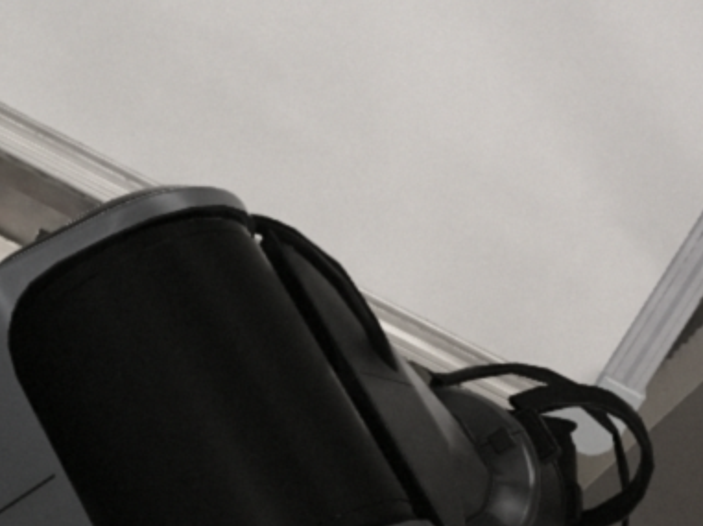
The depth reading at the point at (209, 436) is 33.9 cm.
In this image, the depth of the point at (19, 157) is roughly 75.0 cm.
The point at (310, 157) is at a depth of 74.4 cm.
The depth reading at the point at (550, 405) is 53.1 cm.
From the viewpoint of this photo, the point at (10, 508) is 33.8 cm away.
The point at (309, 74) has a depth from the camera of 73.1 cm.
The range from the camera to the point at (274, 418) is 34.2 cm.
